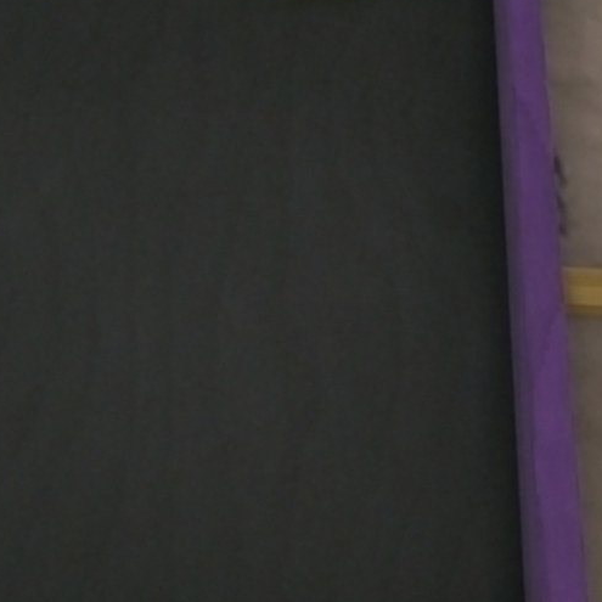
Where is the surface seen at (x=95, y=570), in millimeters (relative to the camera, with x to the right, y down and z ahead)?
(-20, 26, 115)

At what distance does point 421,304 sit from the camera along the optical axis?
0.133 m

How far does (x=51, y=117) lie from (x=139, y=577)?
5.8 cm

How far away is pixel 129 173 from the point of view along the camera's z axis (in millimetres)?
141

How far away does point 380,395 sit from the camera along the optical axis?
0.126 meters

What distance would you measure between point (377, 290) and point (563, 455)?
1.16 inches

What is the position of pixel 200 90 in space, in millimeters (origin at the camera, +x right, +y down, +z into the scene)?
(-12, -25, 148)

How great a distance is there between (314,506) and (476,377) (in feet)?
0.074

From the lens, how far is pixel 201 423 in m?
0.124

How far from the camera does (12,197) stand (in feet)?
0.455

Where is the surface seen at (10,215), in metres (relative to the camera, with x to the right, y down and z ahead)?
(-0.032, -0.009, 0.137)

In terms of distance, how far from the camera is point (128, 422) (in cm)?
12.4

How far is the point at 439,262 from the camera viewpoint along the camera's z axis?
0.136 m

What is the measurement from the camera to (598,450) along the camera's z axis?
5.83 inches

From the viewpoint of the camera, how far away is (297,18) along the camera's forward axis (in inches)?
6.10

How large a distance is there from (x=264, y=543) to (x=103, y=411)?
0.022m
